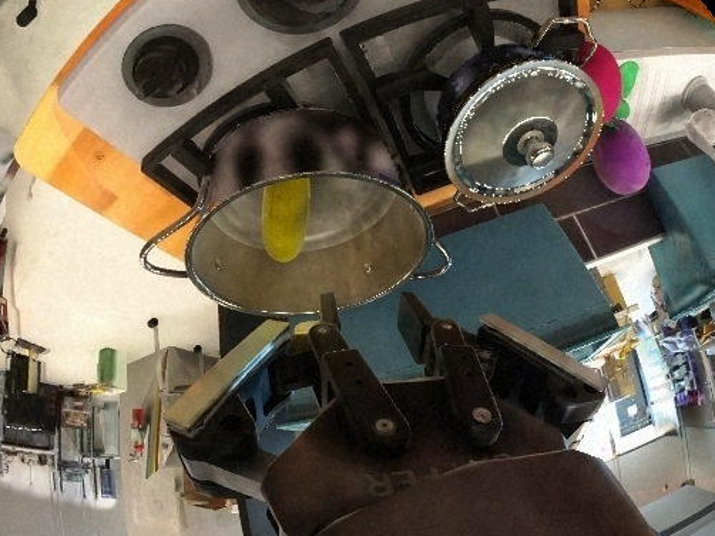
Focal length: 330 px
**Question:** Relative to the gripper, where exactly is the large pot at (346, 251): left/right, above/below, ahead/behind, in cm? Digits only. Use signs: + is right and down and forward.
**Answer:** -0.2, -0.8, 7.7

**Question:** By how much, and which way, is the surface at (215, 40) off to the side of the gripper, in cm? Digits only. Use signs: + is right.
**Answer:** -7.5

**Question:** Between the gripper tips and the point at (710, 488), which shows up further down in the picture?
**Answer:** the point at (710, 488)

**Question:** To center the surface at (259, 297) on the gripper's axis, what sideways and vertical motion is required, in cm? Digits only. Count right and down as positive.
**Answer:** -6.3, 1.4

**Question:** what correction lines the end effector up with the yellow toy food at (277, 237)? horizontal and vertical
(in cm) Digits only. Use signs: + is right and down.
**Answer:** -4.9, -2.8

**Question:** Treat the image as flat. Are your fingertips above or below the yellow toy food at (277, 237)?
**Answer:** below

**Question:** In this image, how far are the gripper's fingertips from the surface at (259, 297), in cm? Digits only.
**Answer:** 8.1

